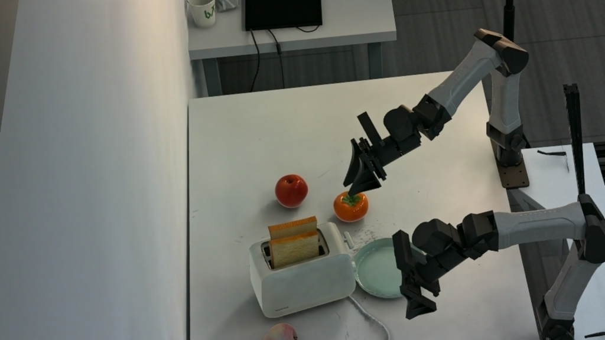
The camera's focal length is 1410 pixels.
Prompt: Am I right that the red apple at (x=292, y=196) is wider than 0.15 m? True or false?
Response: False

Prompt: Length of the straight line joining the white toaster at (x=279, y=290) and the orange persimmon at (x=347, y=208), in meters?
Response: 0.34

